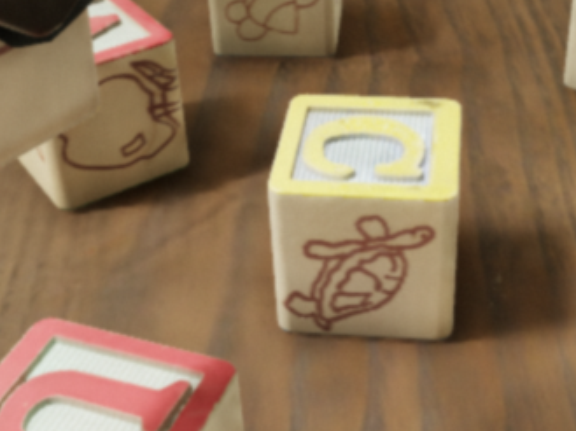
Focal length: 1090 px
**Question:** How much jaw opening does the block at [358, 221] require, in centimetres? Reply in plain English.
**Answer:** The block at [358, 221] has a width of 3.0 centimeters.

